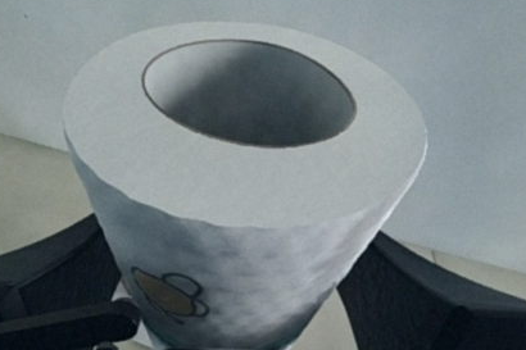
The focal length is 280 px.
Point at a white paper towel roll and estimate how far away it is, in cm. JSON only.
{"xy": [214, 171], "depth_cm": 4.3}
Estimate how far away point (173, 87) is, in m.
0.082
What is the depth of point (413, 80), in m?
0.432
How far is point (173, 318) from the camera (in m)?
0.066
